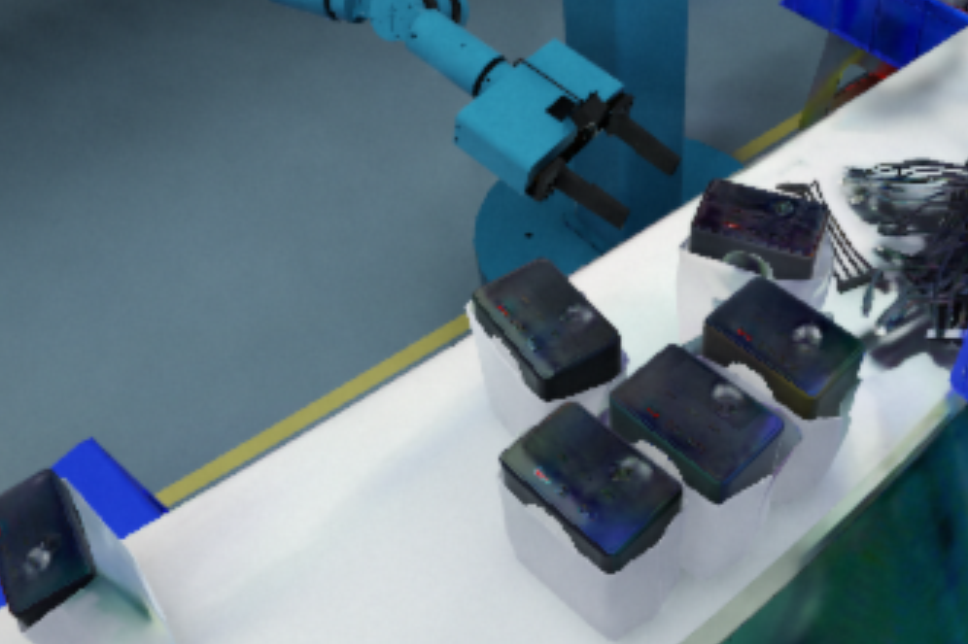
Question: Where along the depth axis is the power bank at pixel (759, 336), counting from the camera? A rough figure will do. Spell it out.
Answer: Sixty-one centimetres

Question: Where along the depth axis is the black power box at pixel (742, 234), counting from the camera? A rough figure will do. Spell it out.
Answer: Sixty-nine centimetres

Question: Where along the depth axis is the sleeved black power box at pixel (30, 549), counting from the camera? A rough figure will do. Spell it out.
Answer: Forty-nine centimetres

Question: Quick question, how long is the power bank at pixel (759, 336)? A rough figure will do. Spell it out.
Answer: Twelve centimetres

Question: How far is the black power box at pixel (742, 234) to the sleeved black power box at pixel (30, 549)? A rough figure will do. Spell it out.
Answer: Fifty-eight centimetres

